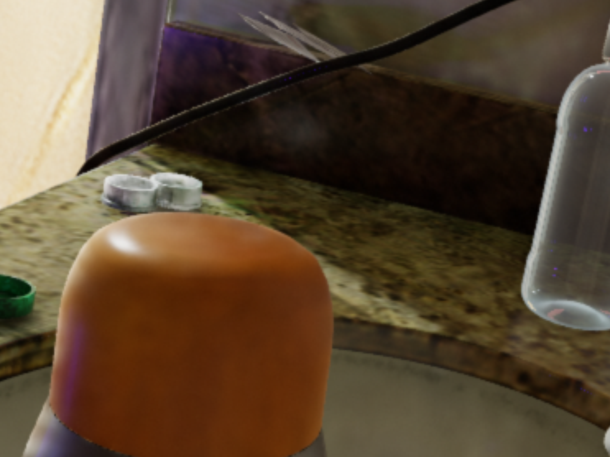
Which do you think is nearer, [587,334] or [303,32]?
[587,334]

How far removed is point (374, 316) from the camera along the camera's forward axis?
2.589 ft

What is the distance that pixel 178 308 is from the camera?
0.628 feet

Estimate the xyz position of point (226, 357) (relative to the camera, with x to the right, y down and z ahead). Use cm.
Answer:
(-1.0, 1.6, 19.2)

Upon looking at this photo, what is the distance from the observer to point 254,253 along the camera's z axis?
20.0 cm

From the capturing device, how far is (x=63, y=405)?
0.663 feet

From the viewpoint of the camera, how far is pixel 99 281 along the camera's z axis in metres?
0.20

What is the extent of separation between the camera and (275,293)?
0.641 feet

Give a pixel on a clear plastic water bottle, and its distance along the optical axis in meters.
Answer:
(605, 237), 0.797 meters

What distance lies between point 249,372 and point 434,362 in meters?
0.59

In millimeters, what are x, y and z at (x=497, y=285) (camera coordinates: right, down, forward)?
(107, 32, 872)

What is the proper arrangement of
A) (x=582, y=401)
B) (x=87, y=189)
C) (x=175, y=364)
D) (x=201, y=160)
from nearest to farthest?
1. (x=175, y=364)
2. (x=582, y=401)
3. (x=87, y=189)
4. (x=201, y=160)

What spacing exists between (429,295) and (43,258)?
7.99 inches

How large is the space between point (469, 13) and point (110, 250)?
2.339 feet

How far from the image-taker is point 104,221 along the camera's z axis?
87.0cm

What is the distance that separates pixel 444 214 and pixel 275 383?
80.7 cm

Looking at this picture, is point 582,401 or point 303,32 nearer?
point 582,401

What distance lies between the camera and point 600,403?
735mm
